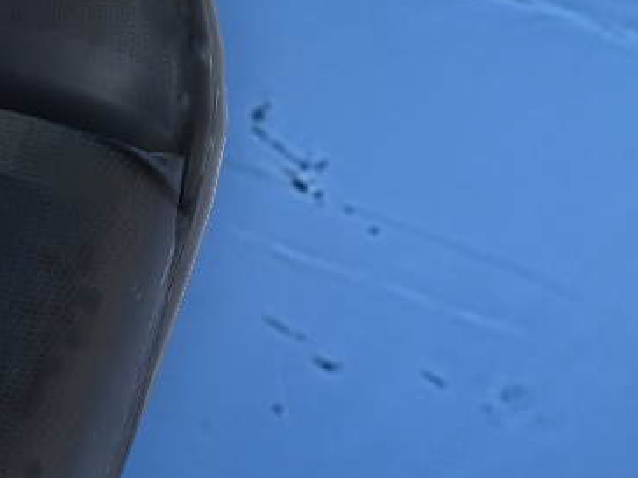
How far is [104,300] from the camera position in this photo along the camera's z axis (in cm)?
17.7

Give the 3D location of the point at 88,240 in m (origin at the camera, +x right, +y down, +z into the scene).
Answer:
(-0.032, 0.000, 0.174)

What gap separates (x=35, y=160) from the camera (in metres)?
0.170

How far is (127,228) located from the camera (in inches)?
7.12

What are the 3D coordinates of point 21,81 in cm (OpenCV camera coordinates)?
(-4.8, -2.5, 20.4)

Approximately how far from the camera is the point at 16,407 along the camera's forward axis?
6.40 inches

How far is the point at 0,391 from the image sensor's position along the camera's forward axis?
0.528 ft

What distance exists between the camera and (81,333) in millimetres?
172

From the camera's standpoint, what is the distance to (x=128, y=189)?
0.181 m

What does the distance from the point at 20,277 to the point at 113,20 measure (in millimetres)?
54

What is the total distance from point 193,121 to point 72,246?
34 mm

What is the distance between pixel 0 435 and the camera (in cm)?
16.1

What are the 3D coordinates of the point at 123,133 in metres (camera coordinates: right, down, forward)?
(-0.031, -0.017, 0.200)

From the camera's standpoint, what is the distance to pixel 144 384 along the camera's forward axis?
19.8 cm
